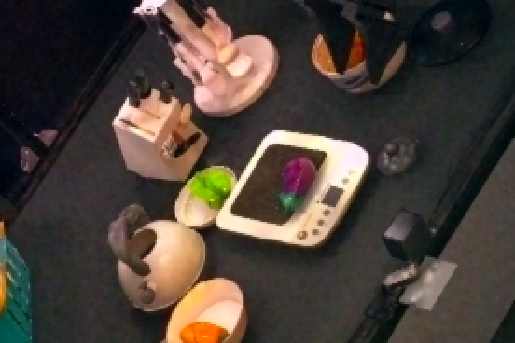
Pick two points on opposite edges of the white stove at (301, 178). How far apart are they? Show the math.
Physical size ≈ 15.9 cm
Opposite edges: (265, 242), (325, 138)
Apparent size = √((325 − 265)² + (242 − 138)²) = 120 px
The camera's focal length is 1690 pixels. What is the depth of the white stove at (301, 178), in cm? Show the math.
Distance = focal length × physical size / apparent size = 1690 × 15.9 / 120 = 223.9 cm
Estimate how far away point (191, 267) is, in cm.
215.9
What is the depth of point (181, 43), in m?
2.305
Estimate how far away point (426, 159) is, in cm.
205.0
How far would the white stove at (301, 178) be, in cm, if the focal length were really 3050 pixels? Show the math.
Distance = focal length × physical size / apparent size = 3050 × 15.9 / 120 = 404.1 cm
